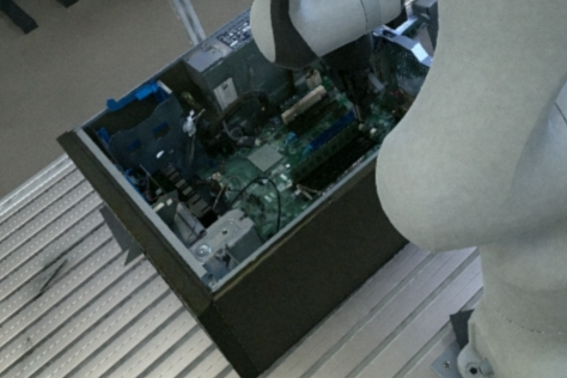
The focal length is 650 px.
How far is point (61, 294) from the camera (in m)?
0.982
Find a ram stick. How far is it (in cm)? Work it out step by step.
Position in the image: (300, 168)
Opposite edges: (291, 178), (358, 126)
Apparent size = sqrt((358 - 291)^2 + (178 - 126)^2) = 85 px
True size ≈ 13.3 cm
Distance = focal length * true size / apparent size = 650 * 13.3 / 85 = 101.7 cm
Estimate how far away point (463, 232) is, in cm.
45.0
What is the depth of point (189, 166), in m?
1.049
